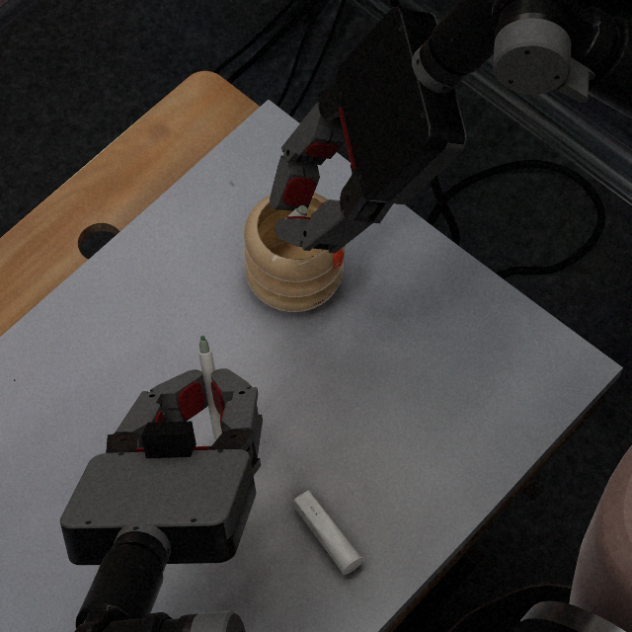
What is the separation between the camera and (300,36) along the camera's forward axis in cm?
283.6

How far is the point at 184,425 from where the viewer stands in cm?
156.6

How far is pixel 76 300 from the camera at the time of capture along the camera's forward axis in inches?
74.78

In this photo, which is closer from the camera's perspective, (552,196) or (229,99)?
(229,99)

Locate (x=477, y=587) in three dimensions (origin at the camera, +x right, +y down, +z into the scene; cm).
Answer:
(21.5, 36.0, 241.4)

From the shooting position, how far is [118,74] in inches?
109.84

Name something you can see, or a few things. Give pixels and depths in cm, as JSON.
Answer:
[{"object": "white glue stick", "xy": [310, 505], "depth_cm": 177.9}]

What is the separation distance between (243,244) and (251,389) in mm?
315

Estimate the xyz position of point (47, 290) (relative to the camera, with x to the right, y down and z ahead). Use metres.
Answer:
(-0.285, -0.027, 1.928)

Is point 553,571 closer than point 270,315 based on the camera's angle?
No

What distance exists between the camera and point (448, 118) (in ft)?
5.119

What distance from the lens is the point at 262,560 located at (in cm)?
177.0

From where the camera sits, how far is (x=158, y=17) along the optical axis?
9.332 ft

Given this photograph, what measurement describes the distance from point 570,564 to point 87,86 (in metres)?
1.031

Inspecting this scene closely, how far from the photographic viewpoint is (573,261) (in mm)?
2647

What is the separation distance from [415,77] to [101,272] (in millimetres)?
496

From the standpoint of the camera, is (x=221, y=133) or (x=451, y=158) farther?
(x=221, y=133)

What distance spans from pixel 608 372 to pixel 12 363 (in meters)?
0.615
